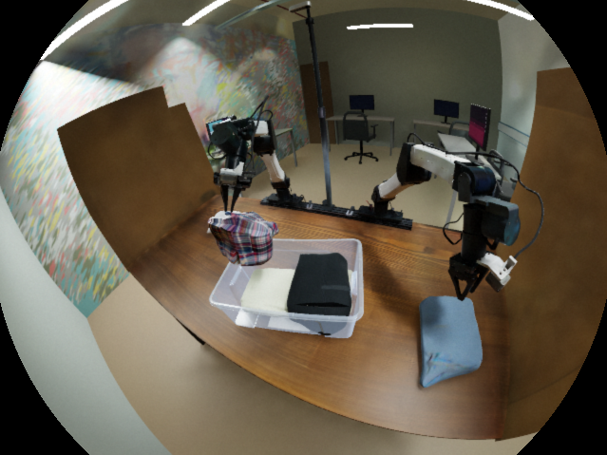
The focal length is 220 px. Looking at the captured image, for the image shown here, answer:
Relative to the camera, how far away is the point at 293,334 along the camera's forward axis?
0.543 m

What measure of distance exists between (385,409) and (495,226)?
0.440 m

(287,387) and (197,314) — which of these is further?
(197,314)

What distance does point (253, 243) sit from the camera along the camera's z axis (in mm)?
513

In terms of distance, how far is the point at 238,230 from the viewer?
50.1 cm

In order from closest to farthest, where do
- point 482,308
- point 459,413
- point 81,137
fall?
point 459,413, point 482,308, point 81,137

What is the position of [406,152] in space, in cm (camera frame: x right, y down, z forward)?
(27.2, -19.8, 50.2)

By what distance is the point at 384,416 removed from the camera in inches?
12.70

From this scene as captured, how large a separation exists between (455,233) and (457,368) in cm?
61.2

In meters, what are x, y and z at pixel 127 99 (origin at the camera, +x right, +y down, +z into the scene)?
(-0.905, -0.660, 0.702)

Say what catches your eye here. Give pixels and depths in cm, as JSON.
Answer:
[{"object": "clear plastic container", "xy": [226, 288], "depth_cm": 57.7}, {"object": "folded blue cloth", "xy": [447, 328], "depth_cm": 42.8}]

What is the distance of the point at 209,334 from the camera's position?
555mm

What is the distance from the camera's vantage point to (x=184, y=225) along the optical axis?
1122 mm

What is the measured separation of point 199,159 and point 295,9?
3.432 ft

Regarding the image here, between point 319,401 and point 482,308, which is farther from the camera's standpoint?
point 482,308

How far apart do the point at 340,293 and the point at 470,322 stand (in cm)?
38.6

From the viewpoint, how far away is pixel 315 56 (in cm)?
61.9

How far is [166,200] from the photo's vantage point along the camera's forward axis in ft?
3.499
